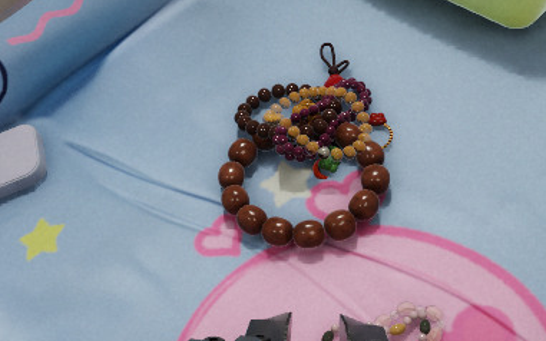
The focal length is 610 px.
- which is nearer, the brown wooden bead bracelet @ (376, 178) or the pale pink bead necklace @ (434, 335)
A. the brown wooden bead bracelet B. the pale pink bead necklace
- B
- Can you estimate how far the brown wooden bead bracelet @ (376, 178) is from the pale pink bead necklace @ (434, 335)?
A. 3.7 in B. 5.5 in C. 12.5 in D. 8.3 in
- A
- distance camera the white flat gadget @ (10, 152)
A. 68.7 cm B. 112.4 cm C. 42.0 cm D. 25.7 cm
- C
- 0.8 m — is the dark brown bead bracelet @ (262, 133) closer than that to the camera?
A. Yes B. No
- A
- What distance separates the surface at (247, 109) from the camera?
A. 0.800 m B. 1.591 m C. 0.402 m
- C
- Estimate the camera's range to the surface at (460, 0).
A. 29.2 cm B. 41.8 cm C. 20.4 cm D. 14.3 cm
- B
